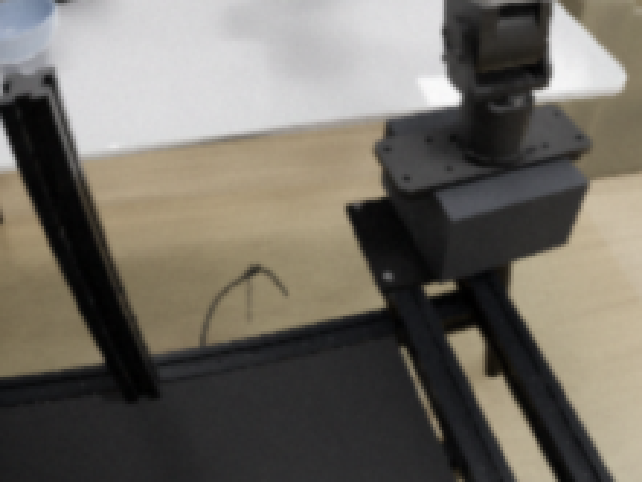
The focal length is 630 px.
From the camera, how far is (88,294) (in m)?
0.408

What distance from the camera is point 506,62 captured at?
0.474 m

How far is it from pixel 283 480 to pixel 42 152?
300mm

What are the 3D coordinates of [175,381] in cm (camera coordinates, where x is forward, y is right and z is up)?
(52.8, -12.5, -12.3)

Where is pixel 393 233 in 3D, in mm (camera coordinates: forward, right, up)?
(598, 69, 7)

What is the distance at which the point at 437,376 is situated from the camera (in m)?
0.503

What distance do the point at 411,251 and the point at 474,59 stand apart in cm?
19.4

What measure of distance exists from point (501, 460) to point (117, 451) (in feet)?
0.985

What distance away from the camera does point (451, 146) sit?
543 mm

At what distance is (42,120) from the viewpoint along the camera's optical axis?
0.992ft

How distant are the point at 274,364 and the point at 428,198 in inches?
7.65

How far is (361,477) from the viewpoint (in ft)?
1.541

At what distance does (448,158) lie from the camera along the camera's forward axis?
1.746 ft

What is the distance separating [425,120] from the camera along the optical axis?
22.92 inches
